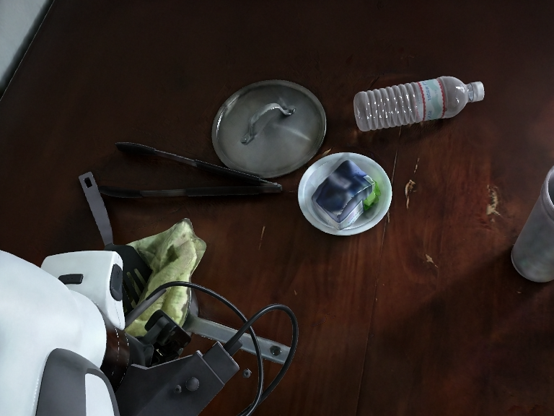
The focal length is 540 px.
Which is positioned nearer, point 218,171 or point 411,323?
point 411,323

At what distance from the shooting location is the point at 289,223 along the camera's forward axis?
32.14 inches

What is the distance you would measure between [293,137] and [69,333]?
594 millimetres

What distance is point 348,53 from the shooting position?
945 mm

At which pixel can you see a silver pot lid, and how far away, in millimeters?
(263, 134), 882 millimeters

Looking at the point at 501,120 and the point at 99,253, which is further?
the point at 501,120

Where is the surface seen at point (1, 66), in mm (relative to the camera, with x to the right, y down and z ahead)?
(-532, -274, 1035)

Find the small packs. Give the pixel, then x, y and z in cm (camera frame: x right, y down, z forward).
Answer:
[348, 183], at (10.0, -3.4, 74.9)

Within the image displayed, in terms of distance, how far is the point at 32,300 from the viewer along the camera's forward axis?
0.995ft

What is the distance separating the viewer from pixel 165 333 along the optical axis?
19.93 inches

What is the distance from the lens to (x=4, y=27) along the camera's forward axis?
1028 millimetres

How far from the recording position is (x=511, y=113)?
0.846m

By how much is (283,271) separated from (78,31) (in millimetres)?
665

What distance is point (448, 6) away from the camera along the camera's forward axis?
37.80 inches

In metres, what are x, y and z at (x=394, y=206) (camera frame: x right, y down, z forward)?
(0.176, -0.002, 0.804)

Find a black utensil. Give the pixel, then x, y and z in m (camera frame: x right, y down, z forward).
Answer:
(192, 192), at (-0.132, -0.024, 0.842)

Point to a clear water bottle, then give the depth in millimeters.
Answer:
(408, 107), 813 millimeters

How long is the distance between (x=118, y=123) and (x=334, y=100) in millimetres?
382

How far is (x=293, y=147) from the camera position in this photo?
2.845 ft

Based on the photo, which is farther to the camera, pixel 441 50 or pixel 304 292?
pixel 441 50

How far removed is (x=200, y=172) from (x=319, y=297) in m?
0.290
